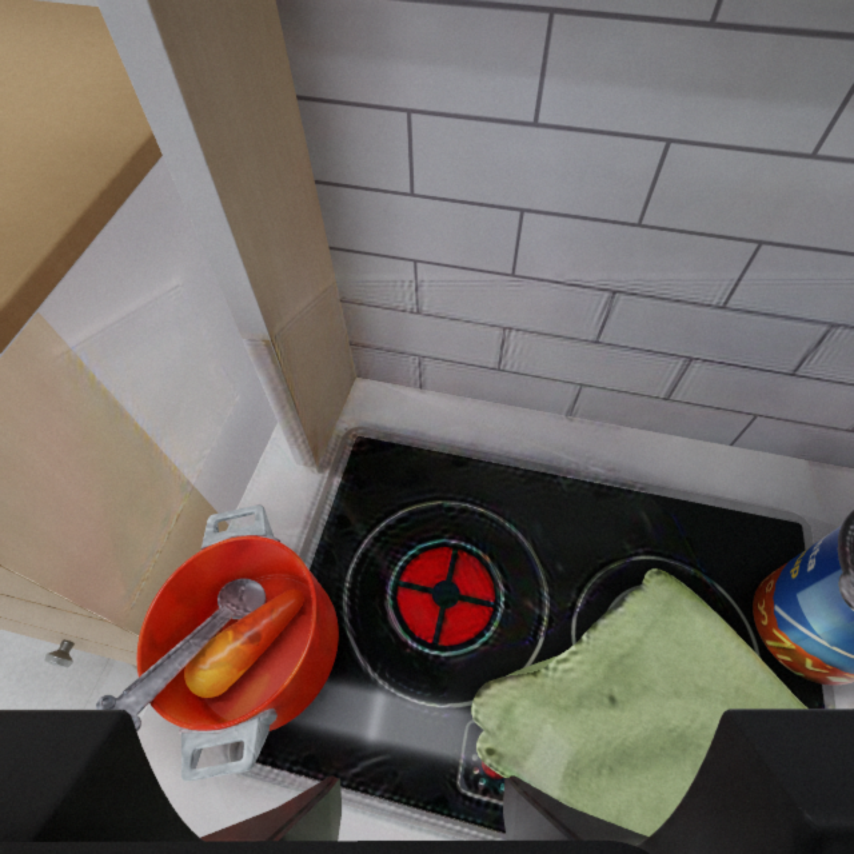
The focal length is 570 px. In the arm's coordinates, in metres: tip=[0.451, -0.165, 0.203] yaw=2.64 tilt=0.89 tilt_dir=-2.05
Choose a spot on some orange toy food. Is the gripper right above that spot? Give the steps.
Orange toy food: at (204, 671)
Spot straight below the gripper: (427, 790)
Error right in the image: about -0.101 m
Error up in the image: about 0.045 m
Image right, in the arm's axes = (cos(yaw), sin(yaw)) = (cos(2.64), sin(2.64)) = (-0.877, 0.481)
Image up, in the arm's axes = (-sin(yaw), cos(yaw)) = (-0.481, -0.877)
Move = error right * image right + error up * image up = -0.101 * (-0.877, 0.481) + 0.045 * (-0.481, -0.877) = (0.067, -0.088) m
Goal = tip + move = (0.451, -0.165) + (0.067, -0.088) = (0.518, -0.253) m
Length of the move = sqrt(0.067^2 + (-0.088)^2) = 0.111 m
Lined up (within 0.02 m)? 0.111 >= 0.02, so no
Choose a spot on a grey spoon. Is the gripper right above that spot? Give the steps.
Grey spoon: at (134, 697)
Spot straight below the gripper: (427, 790)
Error right in the image: about -0.120 m
Error up in the image: about 0.032 m
Image right, in the arm's axes = (cos(yaw), sin(yaw)) = (cos(2.64), sin(2.64)) = (-0.877, 0.481)
Image up, in the arm's axes = (-sin(yaw), cos(yaw)) = (-0.481, -0.877)
Move = error right * image right + error up * image up = -0.120 * (-0.877, 0.481) + 0.032 * (-0.481, -0.877) = (0.090, -0.086) m
Goal = tip + move = (0.451, -0.165) + (0.090, -0.086) = (0.541, -0.251) m
Length of the move = sqrt(0.090^2 + (-0.086)^2) = 0.124 m
Lined up (within 0.02 m)? 0.124 >= 0.02, so no
